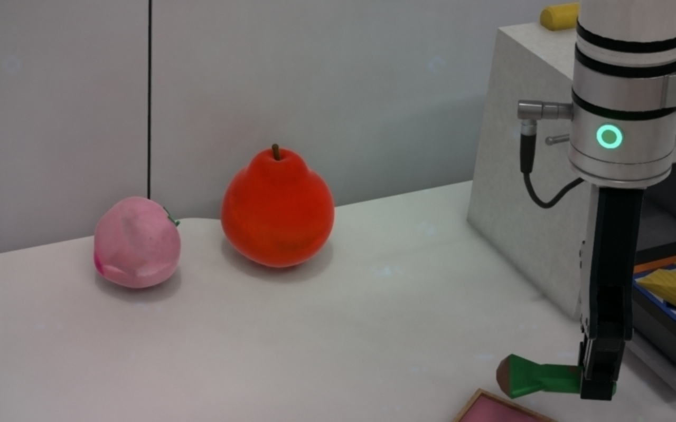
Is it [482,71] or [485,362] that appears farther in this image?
[482,71]

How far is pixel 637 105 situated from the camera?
2.094 ft

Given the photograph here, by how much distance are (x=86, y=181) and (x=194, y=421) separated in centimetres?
23.8

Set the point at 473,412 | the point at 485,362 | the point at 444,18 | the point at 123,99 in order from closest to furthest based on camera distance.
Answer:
the point at 473,412, the point at 485,362, the point at 123,99, the point at 444,18

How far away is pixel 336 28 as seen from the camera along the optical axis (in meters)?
0.97

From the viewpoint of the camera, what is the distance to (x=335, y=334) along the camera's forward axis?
2.886 feet

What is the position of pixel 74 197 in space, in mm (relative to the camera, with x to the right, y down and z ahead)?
(-199, -11, 943)

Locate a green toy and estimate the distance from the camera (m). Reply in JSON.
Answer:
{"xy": [527, 381], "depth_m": 0.756}

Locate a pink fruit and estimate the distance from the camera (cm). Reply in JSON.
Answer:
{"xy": [135, 253], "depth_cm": 87.0}

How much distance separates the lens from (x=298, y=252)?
35.93 inches

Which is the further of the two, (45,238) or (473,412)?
(45,238)

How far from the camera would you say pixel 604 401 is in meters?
0.84

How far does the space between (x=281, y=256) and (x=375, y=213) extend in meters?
0.14

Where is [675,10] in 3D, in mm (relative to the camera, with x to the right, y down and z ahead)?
(167, -99, 617)

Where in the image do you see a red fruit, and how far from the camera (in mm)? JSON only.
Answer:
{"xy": [265, 204], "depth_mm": 904}

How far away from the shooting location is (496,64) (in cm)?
94.4

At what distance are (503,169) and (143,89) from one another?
279 mm

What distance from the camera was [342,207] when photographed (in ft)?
3.37

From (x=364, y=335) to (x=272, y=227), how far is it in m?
0.10

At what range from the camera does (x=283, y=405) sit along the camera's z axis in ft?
2.66
